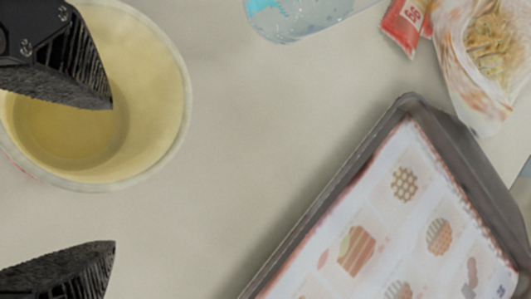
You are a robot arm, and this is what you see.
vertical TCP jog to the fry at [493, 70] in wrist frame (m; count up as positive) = 0.11
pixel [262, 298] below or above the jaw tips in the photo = below
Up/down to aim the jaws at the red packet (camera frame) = up
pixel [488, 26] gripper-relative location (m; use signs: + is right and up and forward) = [0.27, 0.15, 0.31]
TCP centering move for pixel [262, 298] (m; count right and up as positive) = [0.04, -0.10]
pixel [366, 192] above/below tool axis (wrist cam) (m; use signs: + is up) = -0.02
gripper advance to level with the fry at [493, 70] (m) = 0.32
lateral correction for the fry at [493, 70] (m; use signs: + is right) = 0.27
